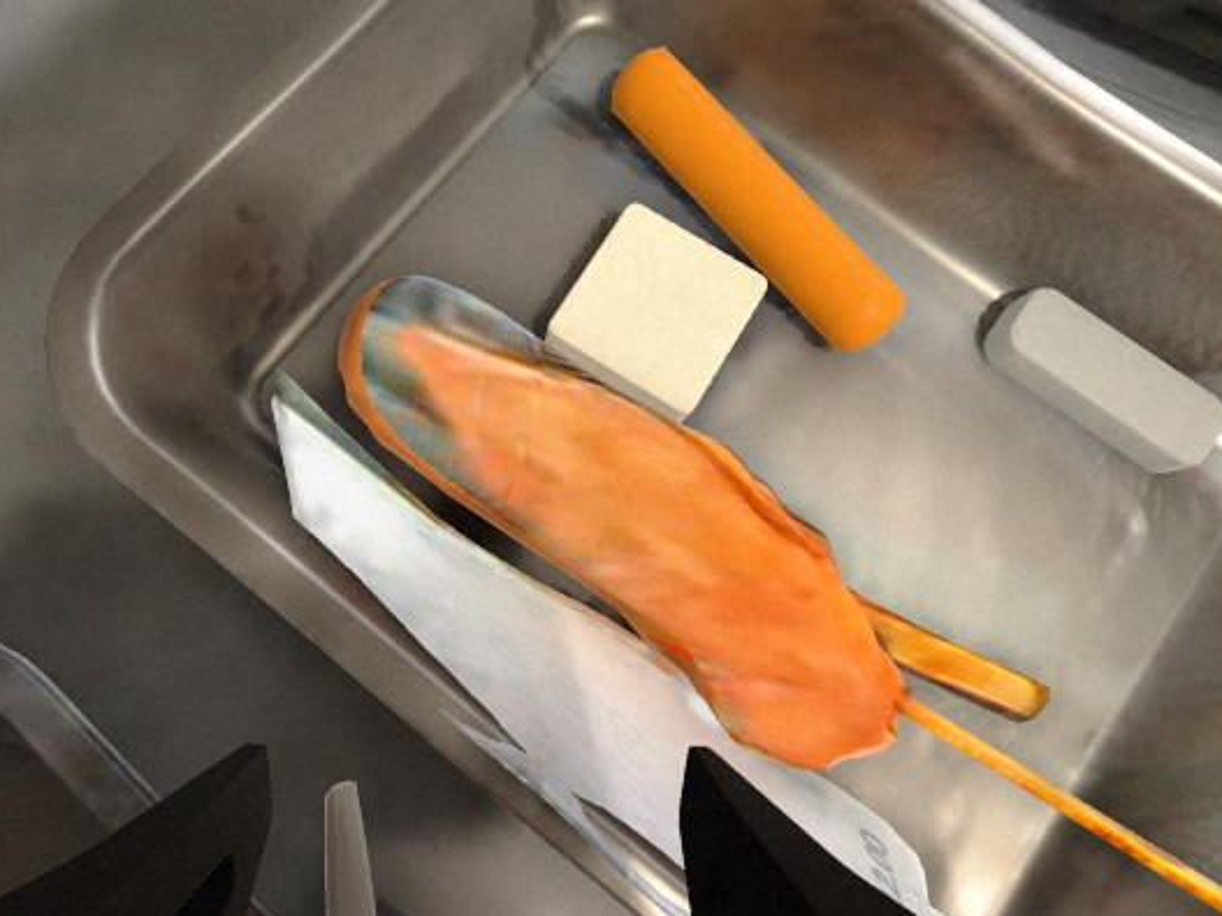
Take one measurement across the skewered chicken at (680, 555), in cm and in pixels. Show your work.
Real span ≈ 15.5 cm
Edge pixels: (351, 310), (899, 719)
Span in the image = √((899 − 351)² + (719 − 310)²) = 684 px
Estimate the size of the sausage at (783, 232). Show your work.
Real span ≈ 9.6 cm
Edge pixels: (623, 67), (883, 335)
Span in the image = √((883 − 623)² + (335 − 67)²) = 373 px
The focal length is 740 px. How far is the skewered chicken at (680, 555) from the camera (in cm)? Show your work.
Depth = focal length × real span ÷ span in the image = 740 × 15.5 ÷ 684 = 16.8 cm
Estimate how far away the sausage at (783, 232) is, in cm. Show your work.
Depth = focal length × real span ÷ span in the image = 740 × 9.6 ÷ 373 = 19.0 cm
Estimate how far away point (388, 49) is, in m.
0.17
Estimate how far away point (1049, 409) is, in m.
0.20
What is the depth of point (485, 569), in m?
0.17
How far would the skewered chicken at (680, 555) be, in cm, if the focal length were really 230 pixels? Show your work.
Depth = focal length × real span ÷ span in the image = 230 × 15.5 ÷ 684 = 5.2 cm
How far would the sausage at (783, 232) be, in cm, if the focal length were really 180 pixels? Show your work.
Depth = focal length × real span ÷ span in the image = 180 × 9.6 ÷ 373 = 4.6 cm
